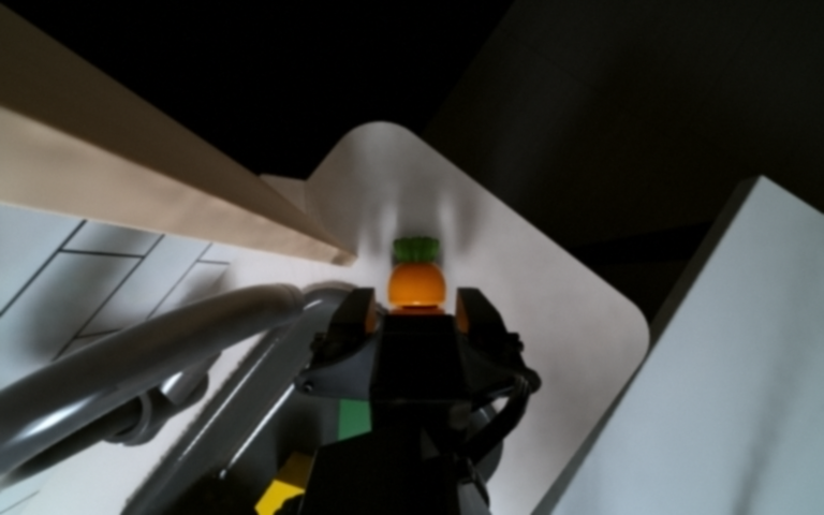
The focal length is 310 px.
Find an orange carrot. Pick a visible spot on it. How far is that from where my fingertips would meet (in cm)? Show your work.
Where the fingertips would meet: at (415, 300), depth ≈ 19.1 cm
Orange carrot: at (423, 294), depth ≈ 18.5 cm
Ahead = object depth − fingertip depth = 18.5 − 19.1 = -0.6 cm
Right of the fingertips ≈ 0.4 cm
Down from the fingertips ≈ -0.4 cm
Straight-line distance = √(ahead² + right² + down²) = √((-0.6)² + 0.4² + (-0.4)²) = 0.8 cm
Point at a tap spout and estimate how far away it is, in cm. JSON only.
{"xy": [39, 441], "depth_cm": 8.2}
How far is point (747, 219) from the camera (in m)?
0.343
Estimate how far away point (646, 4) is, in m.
0.831
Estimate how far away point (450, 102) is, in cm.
81.2
